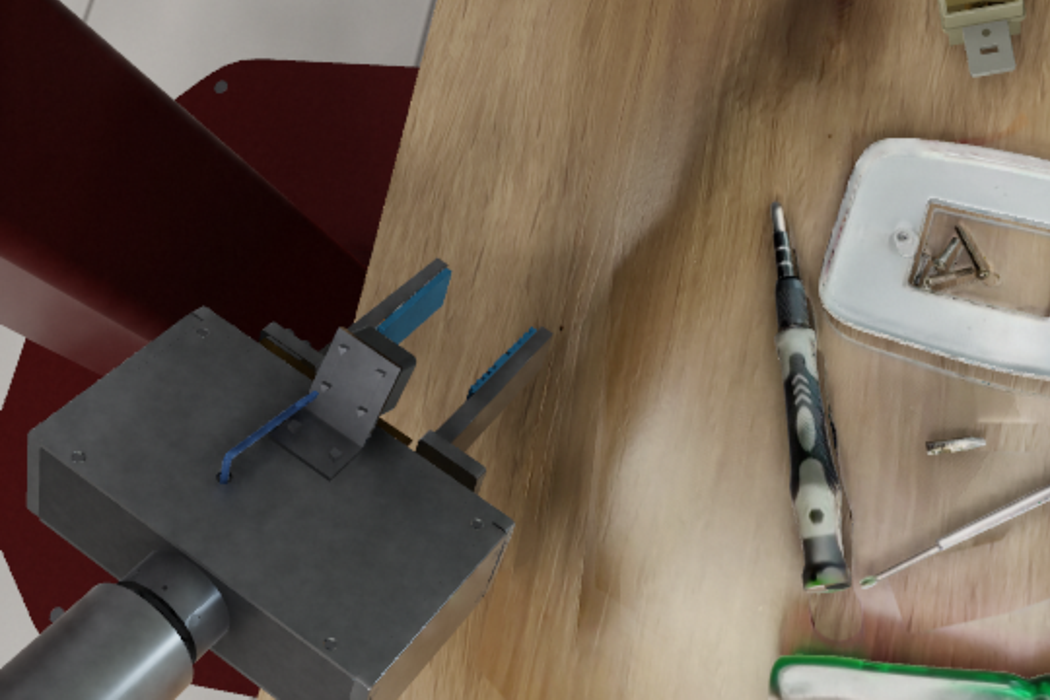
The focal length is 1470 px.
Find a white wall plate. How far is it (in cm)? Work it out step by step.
Location: (977, 335)
Edge pixels: (965, 363), (1018, 153)
Size in pixels = √((1018 − 965)² + (363 − 153)²) = 217 px
Actual size ≈ 9.3 cm
Depth = focal length × actual size / size in pixels = 1470 × 9.3 / 217 = 63.0 cm
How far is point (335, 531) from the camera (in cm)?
49.0
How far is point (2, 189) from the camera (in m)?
0.740
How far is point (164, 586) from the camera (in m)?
0.463
